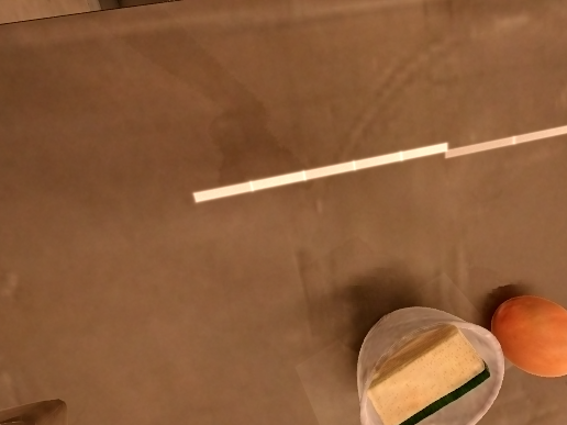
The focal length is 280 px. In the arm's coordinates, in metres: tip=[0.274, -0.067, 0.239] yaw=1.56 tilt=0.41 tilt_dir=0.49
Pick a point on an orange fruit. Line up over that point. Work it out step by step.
Orange fruit: pixel (540, 327)
Spot straight below the gripper: (282, 222)
Offset right in the picture ≈ 0.225 m
Offset up in the picture ≈ -0.100 m
Picture right, in the arm's axes = (cos(yaw), sin(yaw)) = (cos(1.56), sin(1.56)) = (0.011, 1.000)
Picture up, in the arm's axes = (-sin(yaw), cos(yaw)) = (-1.000, 0.011)
Move = offset right · picture right + offset up · picture up = 0.225 · (0.011, 1.000) + (-0.100) · (-1.000, 0.011) = (0.102, 0.224) m
Goal = tip + move = (0.274, -0.067) + (0.102, 0.224) = (0.376, 0.157) m
Distance to move = √(0.102² + 0.224²) = 0.246 m
Lined up already (within 0.02 m)? 0.246 ≥ 0.02, so no
